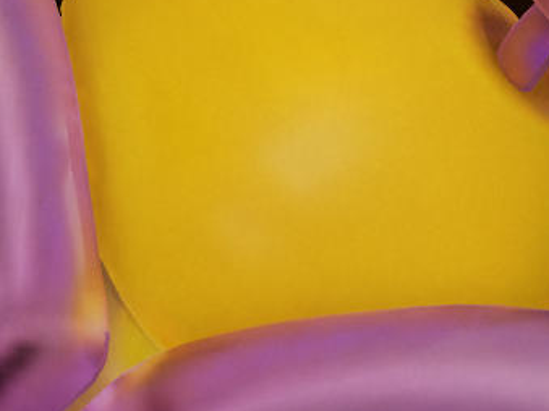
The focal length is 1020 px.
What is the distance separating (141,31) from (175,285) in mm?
15

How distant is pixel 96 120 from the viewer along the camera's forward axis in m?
0.06

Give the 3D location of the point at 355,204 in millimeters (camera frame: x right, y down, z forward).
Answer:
(4, 0, 56)

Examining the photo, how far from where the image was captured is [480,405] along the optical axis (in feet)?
0.17

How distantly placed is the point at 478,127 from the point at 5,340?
0.03m

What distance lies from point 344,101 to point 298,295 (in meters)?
0.01

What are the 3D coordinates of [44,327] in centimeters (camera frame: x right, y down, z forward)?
(-1.3, 0.7, 5.6)

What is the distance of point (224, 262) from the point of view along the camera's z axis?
56mm

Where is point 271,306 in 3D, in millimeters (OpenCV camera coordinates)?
(0, 6, 56)

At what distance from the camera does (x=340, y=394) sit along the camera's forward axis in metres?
0.05

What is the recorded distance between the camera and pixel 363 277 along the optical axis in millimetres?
56

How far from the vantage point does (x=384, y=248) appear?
2.23 inches

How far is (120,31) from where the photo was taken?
0.195 ft

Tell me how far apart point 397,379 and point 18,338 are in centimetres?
2.1

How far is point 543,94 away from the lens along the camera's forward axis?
0.06m

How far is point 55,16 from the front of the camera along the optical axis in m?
0.06
